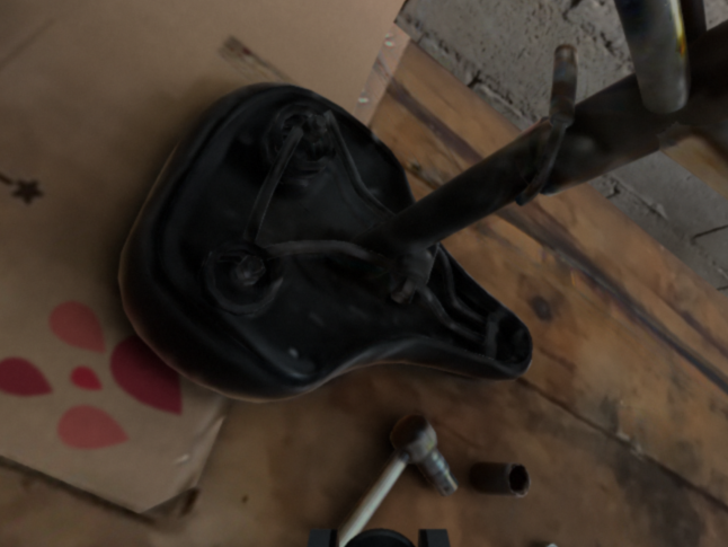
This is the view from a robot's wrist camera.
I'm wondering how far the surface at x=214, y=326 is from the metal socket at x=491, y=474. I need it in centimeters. 21.9 centimetres
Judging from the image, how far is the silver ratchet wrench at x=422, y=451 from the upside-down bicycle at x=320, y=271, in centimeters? 12.7 centimetres
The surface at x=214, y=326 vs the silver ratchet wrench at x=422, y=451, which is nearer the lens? the surface at x=214, y=326
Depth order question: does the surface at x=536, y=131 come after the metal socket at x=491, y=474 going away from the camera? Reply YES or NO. NO
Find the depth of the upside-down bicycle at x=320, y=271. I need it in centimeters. 34.1 centimetres
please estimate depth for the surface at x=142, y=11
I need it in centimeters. 35.0 centimetres
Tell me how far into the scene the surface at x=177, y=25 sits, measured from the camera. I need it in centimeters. 36.0 centimetres
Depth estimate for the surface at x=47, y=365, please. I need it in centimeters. 27.5 centimetres
